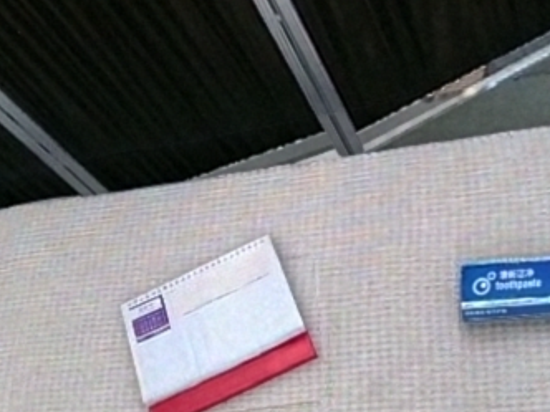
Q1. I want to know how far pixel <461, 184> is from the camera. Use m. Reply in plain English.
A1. That's 1.084 meters.

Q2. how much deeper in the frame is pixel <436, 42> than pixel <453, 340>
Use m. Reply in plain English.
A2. The gap is 0.757 meters.

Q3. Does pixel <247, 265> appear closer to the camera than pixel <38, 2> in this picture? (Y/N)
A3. Y

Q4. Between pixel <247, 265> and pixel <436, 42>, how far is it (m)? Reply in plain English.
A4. ~0.834 meters

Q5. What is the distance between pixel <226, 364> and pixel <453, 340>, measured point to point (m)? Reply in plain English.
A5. Roughly 0.265 meters.

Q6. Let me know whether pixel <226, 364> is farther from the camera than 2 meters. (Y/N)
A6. N

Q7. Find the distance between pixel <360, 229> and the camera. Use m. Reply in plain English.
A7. Maybe 1.102 meters.

